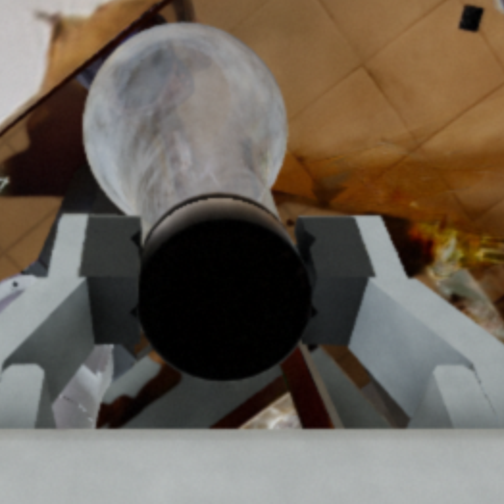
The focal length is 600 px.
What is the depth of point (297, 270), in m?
0.10
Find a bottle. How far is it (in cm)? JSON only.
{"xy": [166, 93], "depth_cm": 19.6}
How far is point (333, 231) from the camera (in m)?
0.10
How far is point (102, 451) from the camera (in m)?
0.06
